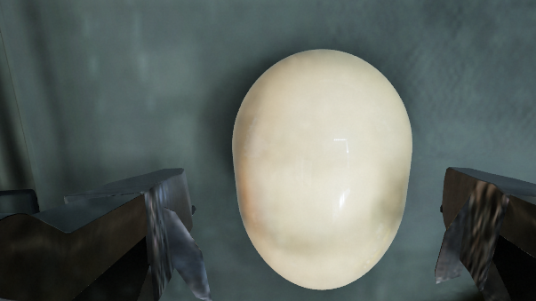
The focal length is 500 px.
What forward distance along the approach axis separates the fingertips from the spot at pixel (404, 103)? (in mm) 19mm along the approach axis.
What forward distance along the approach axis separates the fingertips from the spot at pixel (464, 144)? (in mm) 19mm along the approach axis.
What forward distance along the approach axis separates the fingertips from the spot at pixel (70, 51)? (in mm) 20mm along the approach axis.
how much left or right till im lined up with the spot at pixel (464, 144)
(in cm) Just about 4.4cm right.
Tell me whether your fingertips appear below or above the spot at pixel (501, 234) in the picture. In the picture, the fingertips are above the spot at pixel (501, 234).
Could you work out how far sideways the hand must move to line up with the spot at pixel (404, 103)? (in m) Around 0.026m right.
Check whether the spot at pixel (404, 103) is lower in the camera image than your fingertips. No.
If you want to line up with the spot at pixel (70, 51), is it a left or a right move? The spot at pixel (70, 51)? left.
